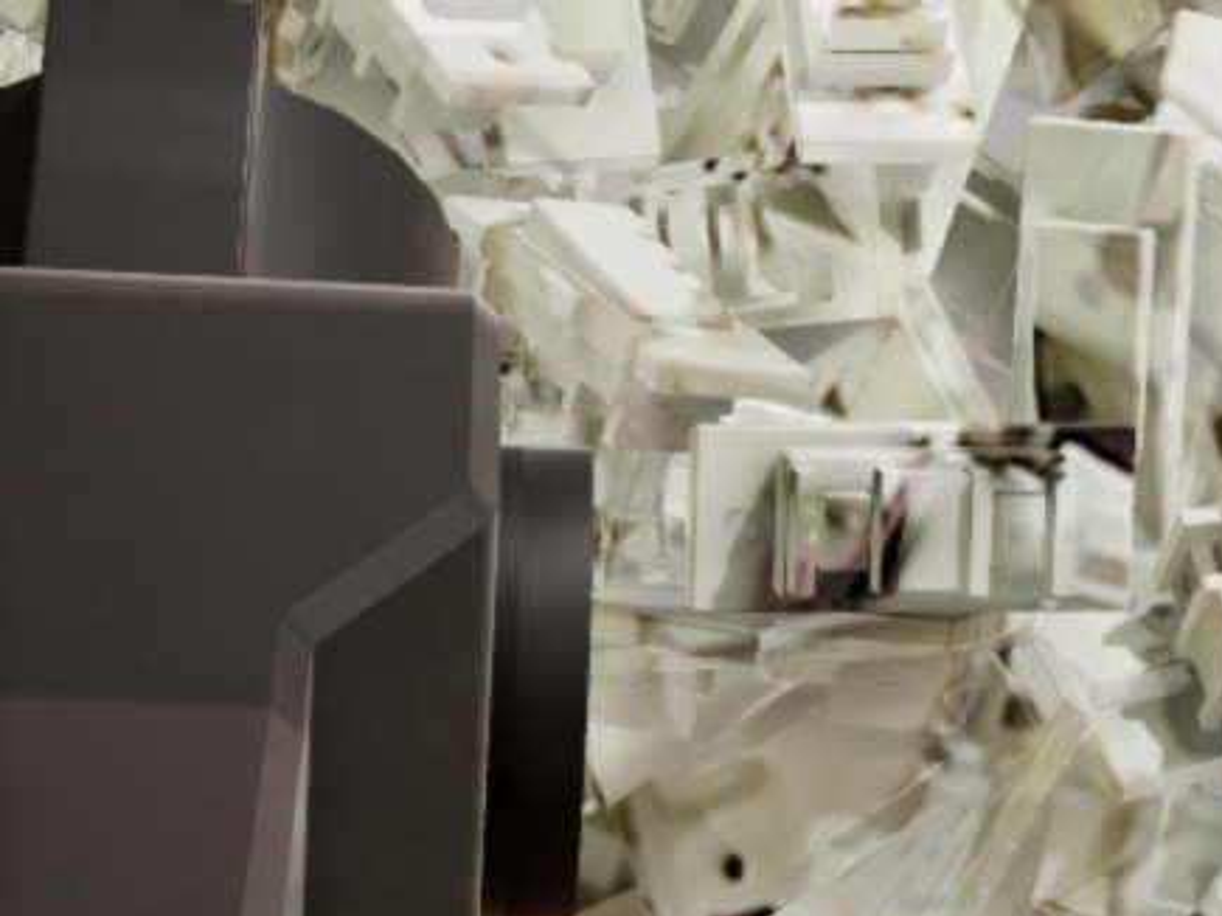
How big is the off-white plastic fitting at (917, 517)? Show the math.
True size ≈ 5.6 cm
Edges: (688, 517), (1132, 517)
Size in pixels = 1132 - 688 = 444 px
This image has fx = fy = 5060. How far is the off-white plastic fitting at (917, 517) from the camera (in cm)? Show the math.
Distance from the camera = focal length × true size / size in pixels = 5060 × 5.6 / 444 = 63.8 cm
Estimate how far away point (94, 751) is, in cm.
28.9
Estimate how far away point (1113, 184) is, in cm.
66.2
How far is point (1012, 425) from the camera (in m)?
0.624
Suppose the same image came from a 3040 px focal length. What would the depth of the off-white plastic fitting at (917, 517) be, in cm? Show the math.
Distance from the camera = focal length × true size / size in pixels = 3040 × 5.6 / 444 = 38.3 cm
